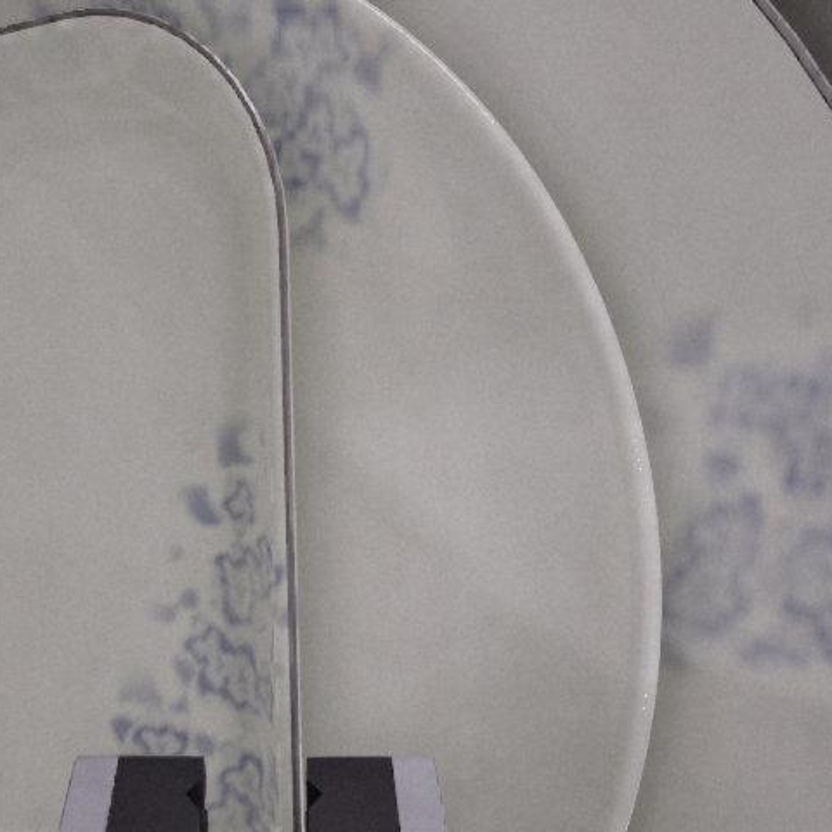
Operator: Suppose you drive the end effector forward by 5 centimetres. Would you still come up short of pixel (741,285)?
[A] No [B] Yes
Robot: A
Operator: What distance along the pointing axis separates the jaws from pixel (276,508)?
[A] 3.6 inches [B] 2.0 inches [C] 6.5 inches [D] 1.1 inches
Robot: D
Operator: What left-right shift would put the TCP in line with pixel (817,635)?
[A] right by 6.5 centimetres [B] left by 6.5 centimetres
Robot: A
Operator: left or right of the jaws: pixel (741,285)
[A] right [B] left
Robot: A
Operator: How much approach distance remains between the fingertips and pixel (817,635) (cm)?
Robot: 0.6 centimetres.
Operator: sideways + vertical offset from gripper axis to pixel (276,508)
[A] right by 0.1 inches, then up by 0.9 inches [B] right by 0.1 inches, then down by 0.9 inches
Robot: A
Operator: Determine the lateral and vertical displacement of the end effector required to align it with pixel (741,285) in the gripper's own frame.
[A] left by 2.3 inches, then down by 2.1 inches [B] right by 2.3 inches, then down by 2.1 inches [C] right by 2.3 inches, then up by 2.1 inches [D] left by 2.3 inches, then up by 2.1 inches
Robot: C
